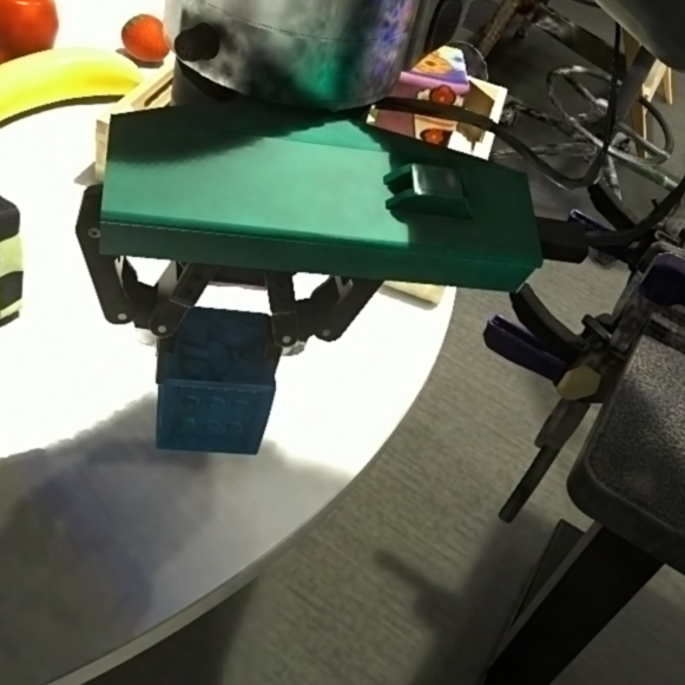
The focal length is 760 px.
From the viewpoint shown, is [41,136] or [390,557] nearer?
[41,136]

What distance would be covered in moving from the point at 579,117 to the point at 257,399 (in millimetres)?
1916

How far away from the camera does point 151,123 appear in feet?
0.70

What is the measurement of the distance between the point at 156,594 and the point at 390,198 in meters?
0.24

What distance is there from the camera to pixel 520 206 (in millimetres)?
242

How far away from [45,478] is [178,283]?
0.14m

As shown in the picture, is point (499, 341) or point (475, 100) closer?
point (499, 341)

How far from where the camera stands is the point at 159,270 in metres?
0.53

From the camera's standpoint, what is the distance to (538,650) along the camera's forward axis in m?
0.96

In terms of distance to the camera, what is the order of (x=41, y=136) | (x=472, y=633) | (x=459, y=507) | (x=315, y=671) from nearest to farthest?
(x=41, y=136) → (x=315, y=671) → (x=472, y=633) → (x=459, y=507)

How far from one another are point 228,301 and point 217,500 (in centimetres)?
15.9

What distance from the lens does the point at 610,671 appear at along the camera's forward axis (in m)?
1.21

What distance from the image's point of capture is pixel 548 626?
931 mm

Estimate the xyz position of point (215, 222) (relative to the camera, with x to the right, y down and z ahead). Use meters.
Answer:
(-0.034, -0.033, 0.206)

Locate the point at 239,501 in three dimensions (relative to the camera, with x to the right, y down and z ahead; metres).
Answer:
(-0.055, 0.086, 0.413)

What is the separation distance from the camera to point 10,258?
433 millimetres

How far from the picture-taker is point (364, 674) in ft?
3.64
